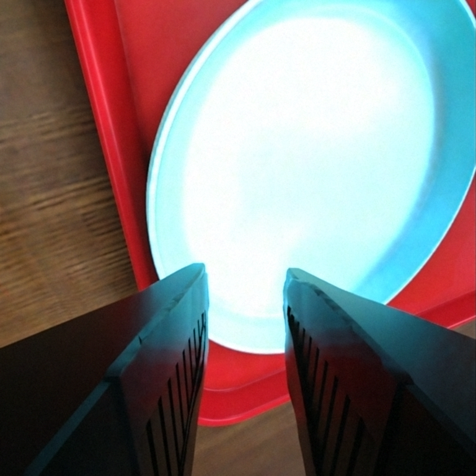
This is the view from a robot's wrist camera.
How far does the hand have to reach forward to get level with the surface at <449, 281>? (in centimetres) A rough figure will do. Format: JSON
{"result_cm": 16}
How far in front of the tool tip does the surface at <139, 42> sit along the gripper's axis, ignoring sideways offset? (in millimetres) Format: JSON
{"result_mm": 66}
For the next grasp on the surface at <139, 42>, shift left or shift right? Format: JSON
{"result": "left"}
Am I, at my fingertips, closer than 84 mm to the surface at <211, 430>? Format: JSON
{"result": false}
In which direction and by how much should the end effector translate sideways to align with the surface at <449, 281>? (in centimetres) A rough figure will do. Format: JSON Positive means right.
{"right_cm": 17}
